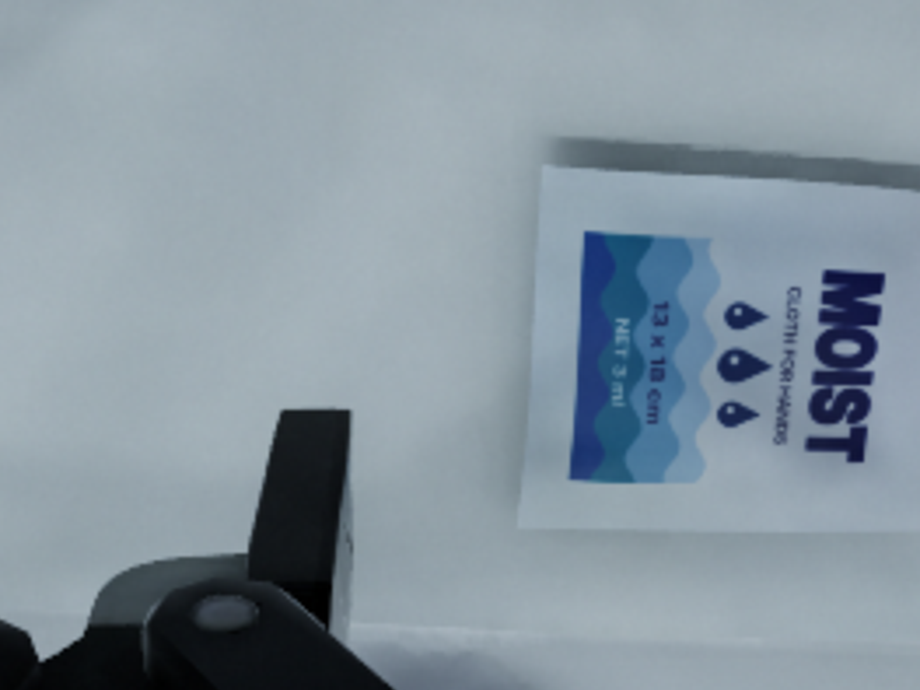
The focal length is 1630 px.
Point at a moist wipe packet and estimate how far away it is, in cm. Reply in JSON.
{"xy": [638, 390], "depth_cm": 22.4}
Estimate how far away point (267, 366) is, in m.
0.229
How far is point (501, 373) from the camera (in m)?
0.230
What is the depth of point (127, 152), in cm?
21.7
